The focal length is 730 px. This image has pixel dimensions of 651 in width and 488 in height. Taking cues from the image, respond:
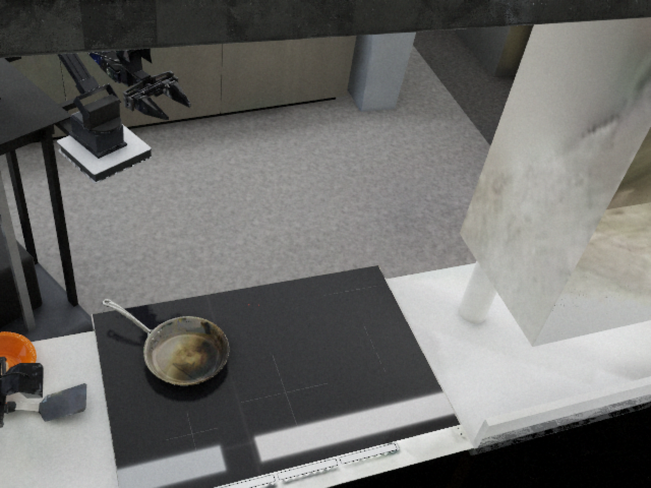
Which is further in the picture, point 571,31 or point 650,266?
point 650,266

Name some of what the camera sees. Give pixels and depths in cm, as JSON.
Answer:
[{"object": "pan", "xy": [195, 359], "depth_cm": 180.8}, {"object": "dark utensil", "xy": [62, 405], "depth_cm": 166.2}]

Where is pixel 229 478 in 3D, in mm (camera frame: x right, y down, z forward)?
(-211, 515, 1602)

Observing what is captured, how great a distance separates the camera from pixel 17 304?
268.3 centimetres

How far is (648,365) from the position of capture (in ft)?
6.511

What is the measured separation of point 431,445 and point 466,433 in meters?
0.097

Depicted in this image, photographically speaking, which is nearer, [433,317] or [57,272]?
[433,317]

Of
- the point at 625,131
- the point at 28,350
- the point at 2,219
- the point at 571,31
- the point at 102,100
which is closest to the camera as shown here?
the point at 625,131

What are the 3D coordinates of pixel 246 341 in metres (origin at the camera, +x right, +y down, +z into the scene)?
(-0.202, 0.249, 1.870)

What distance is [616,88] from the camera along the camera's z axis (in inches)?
44.53

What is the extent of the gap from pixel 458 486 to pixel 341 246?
1653mm

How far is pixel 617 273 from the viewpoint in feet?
5.375

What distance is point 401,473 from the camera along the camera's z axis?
174.4 centimetres

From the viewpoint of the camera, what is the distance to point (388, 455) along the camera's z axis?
168.8cm

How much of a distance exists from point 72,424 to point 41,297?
1.247 m

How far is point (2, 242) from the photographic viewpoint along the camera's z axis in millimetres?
2631

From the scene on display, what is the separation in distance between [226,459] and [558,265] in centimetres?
84.1

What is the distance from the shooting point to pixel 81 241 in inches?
126.75
